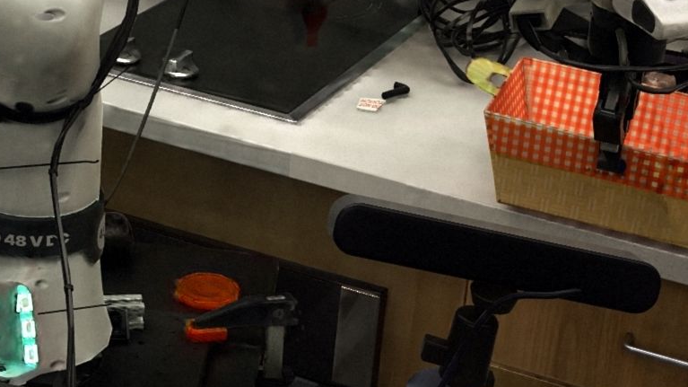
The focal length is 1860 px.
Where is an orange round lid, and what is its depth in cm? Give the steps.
Position in the image: (198, 290)
Opposite edges: (174, 291), (240, 291)
Size in the image = 240 - 174 = 66 px
Real size ~ 6.5 cm
Distance = focal length * real size / size in the image = 1860 * 6.5 / 66 = 183.2 cm
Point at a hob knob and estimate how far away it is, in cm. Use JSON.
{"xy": [187, 69], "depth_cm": 211.5}
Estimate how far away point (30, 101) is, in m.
1.472
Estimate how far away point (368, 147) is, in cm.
198.7
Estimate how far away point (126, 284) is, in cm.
184.8
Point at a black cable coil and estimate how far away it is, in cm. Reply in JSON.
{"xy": [464, 32], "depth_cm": 229.4}
